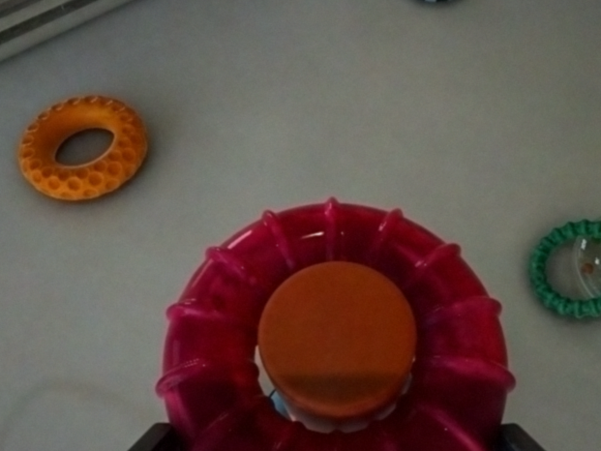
- sensor-to-orange ring at column 82, row 181 distance: 38.7 centimetres.
- depth at the point at column 124, row 382: 33.4 centimetres.
- the point at column 197, row 176 observed depth: 41.1 centimetres.
- distance camera to the point at column 250, row 315: 15.3 centimetres.
- distant one of the point at column 408, row 43, the point at column 476, row 283: The point at column 408, row 43.
- d(the orange ring at column 82, row 181, the point at column 173, row 51): 15.6 centimetres.
- distance camera to the point at column 346, row 7: 50.2 centimetres.
